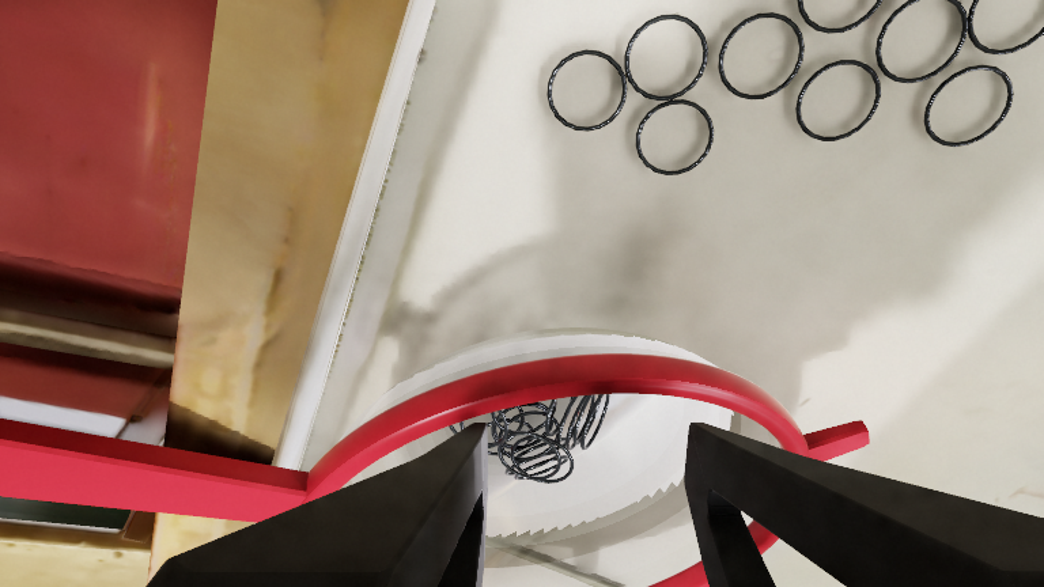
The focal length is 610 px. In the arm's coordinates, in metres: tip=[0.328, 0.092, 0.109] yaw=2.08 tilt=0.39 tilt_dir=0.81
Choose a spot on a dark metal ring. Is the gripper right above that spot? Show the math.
Dark metal ring: pixel (627, 53)
Going straight down, the gripper lands at: (556, 328)
Offset right in the picture ≈ 0.020 m
Offset up in the picture ≈ 0.056 m
Picture right, in the arm's axes = (cos(yaw), sin(yaw)) = (cos(2.08), sin(2.08)) = (-0.487, 0.873)
Picture up, in the arm's axes = (-sin(yaw), cos(yaw)) = (-0.873, -0.487)
Move = offset right * picture right + offset up * picture up = 0.020 * (-0.487, 0.873) + 0.056 * (-0.873, -0.487) = (-0.059, -0.010) m
Target = tip + move = (0.328, 0.092) + (-0.059, -0.010) = (0.269, 0.082) m
Length of the move = sqrt((-0.059)^2 + (-0.010)^2) = 0.060 m
Lined up (within 0.02 m)? 0.060 >= 0.02, so no
